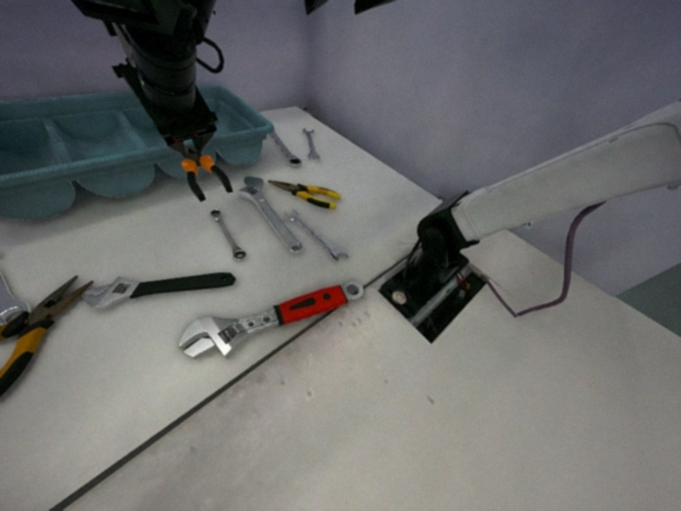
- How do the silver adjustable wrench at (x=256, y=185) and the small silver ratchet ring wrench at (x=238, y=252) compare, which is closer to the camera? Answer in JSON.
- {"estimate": "small silver ratchet ring wrench"}
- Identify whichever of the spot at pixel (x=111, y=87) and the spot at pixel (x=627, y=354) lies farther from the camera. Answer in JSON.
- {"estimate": "spot at pixel (x=111, y=87)"}
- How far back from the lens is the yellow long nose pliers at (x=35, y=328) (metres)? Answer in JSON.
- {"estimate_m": 0.290}
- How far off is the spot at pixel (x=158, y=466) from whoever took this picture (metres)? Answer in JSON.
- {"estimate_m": 0.237}
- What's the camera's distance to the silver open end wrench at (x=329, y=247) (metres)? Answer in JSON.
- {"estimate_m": 0.451}
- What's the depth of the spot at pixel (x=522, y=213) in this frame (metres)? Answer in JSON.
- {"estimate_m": 0.266}
